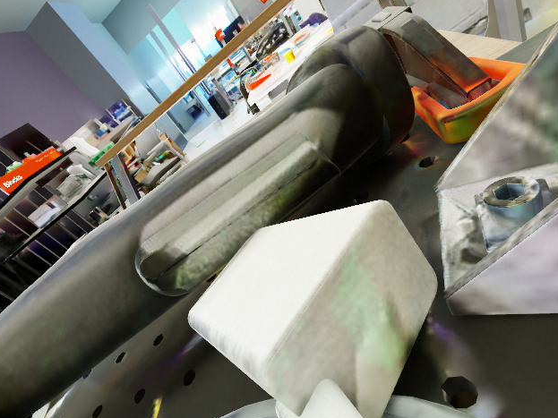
Q1. Of the two, pixel <338, 73> and pixel <546, 357>, which one is farther back? Reply in plain English.
A1. It would be pixel <338, 73>.

Q2. Say the depth of the white charger at <372, 296>. I need it in centimetres. Reply in plain English.
A2. Depth: 5.1 cm.

Q3. is pixel <311, 233> behind pixel <428, 148> depth-wise
A3. No.

